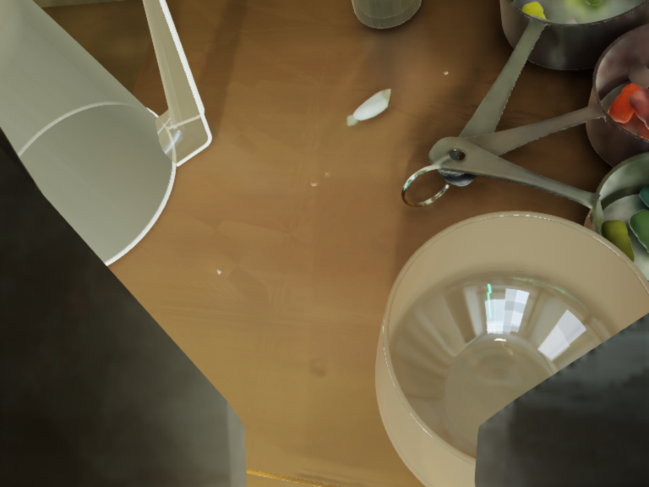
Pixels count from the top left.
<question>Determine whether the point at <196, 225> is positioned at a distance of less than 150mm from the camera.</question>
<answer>no</answer>
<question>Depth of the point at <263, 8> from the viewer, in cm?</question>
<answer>approximately 37.2cm</answer>
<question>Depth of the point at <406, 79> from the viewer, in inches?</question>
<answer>approximately 12.5in</answer>
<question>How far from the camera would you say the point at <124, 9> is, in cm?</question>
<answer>approximately 40.8cm</answer>
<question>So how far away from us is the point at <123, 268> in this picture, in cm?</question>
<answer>approximately 31.1cm</answer>
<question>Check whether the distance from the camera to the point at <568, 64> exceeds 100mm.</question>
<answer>yes</answer>
